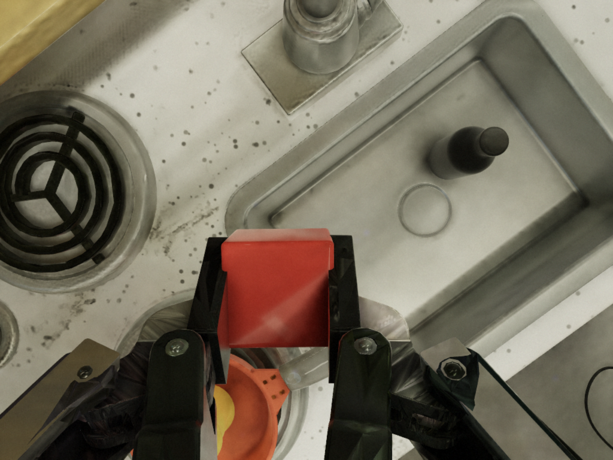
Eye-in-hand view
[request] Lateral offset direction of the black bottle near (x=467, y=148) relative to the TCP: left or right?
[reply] right
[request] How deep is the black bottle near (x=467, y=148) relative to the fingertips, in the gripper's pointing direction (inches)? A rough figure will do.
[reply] 7
